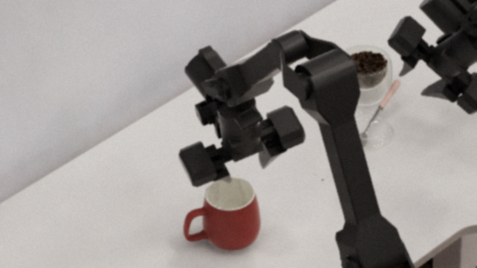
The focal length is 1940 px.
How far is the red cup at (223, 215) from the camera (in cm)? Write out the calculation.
Physical span ≈ 11.4 cm
Edge pixels: (216, 247), (234, 176)
Span in the image = √((234 - 216)² + (247 - 176)²) = 73 px
Distance from the camera = focal length · physical span / span in the image = 1940 · 11.4 / 73 = 303.0 cm
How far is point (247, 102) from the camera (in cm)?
279.9
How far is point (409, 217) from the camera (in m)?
3.089
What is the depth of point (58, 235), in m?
3.103
